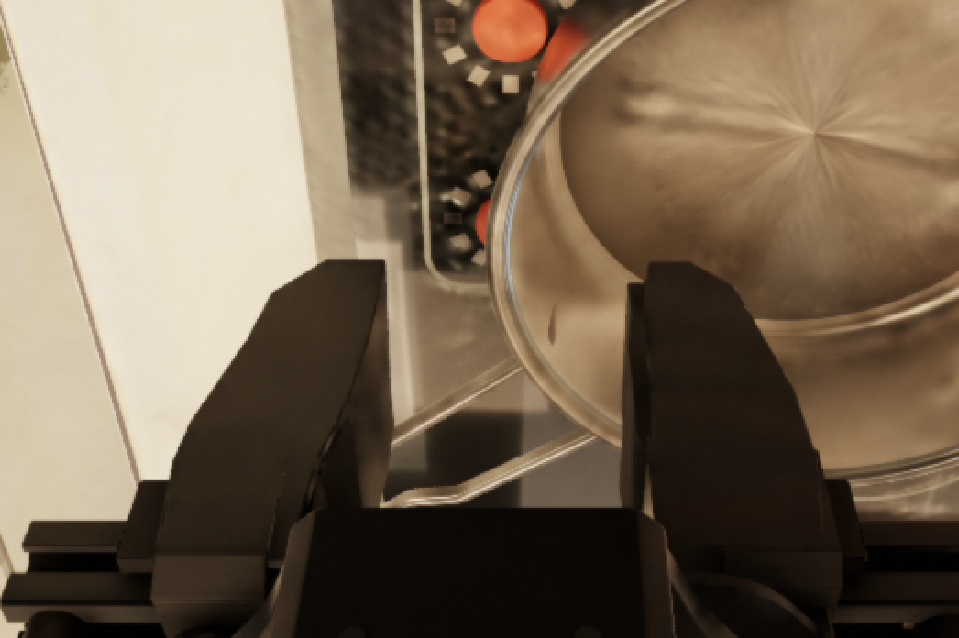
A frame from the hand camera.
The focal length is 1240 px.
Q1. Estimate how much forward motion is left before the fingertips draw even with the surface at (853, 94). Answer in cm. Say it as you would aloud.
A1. Four centimetres.

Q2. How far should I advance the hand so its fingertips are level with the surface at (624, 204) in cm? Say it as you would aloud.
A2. Four centimetres.

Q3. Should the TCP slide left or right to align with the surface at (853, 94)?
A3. Right.

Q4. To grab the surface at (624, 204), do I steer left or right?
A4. Right.

